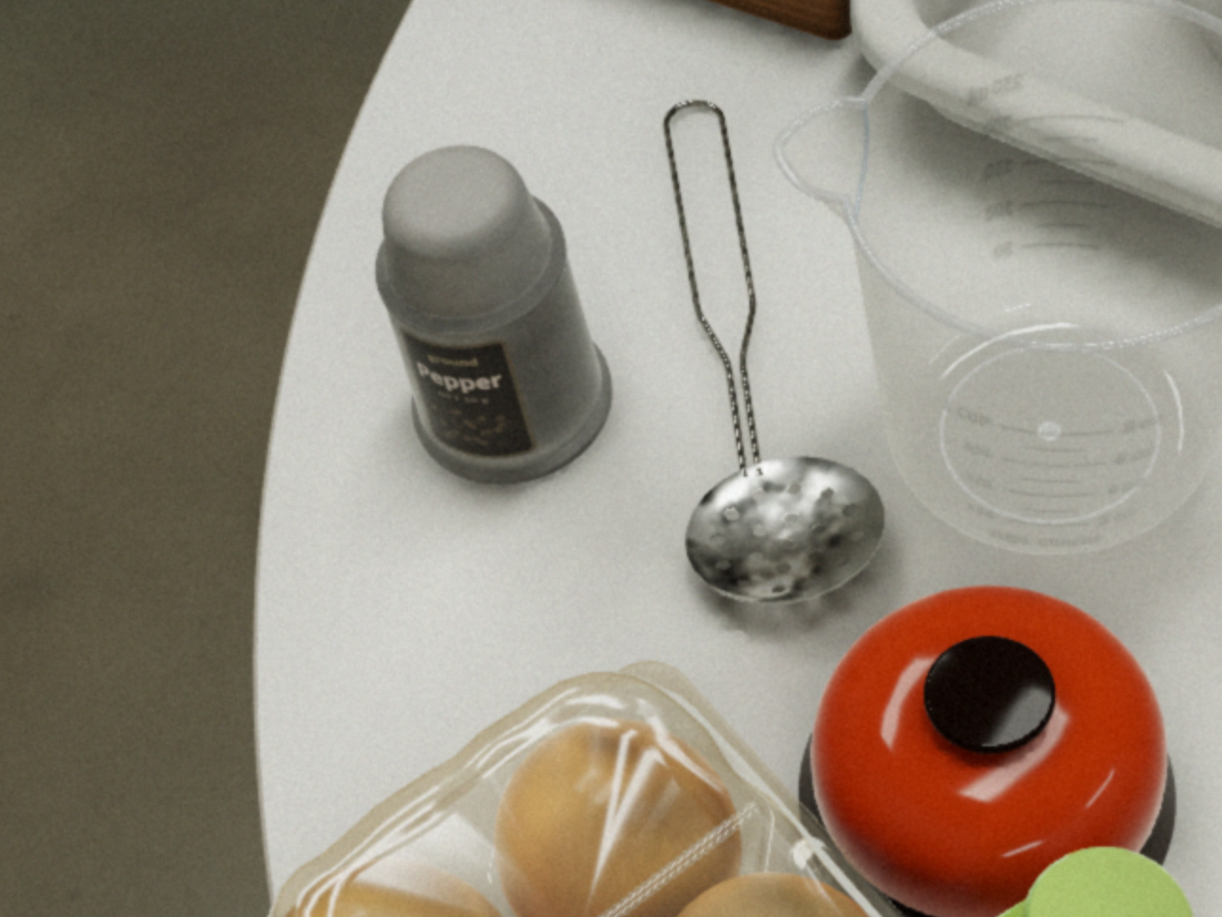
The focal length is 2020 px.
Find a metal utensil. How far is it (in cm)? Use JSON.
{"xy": [767, 545], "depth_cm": 42.8}
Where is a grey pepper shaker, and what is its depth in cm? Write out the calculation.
Location: (450, 276)
Edge pixels: (397, 343), (574, 284)
Apparent size = sqrt((574 - 397)**2 + (343 - 284)**2) = 187 px
Physical size ~ 3.9 cm
Depth = focal length * physical size / apparent size = 2020 * 3.9 / 187 = 42.1 cm
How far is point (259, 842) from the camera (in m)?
1.247
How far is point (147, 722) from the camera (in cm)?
130.0
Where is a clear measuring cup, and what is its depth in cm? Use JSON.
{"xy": [1107, 135], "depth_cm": 40.4}
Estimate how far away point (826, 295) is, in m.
0.460
